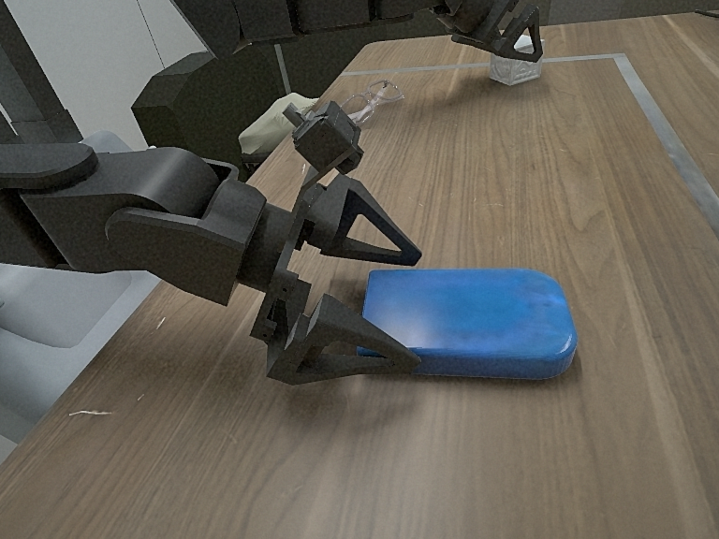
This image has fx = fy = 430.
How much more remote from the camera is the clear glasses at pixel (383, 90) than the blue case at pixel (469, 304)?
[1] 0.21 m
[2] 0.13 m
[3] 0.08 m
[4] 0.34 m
[4]
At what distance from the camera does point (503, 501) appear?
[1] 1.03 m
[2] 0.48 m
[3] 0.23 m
[3]
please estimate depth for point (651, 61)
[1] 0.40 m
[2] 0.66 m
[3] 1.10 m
[2]
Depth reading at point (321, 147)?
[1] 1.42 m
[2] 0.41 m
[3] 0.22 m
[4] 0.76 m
[3]
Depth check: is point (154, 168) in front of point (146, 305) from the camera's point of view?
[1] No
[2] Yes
[2]
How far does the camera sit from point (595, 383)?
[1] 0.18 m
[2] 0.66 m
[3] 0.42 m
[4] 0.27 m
[4]
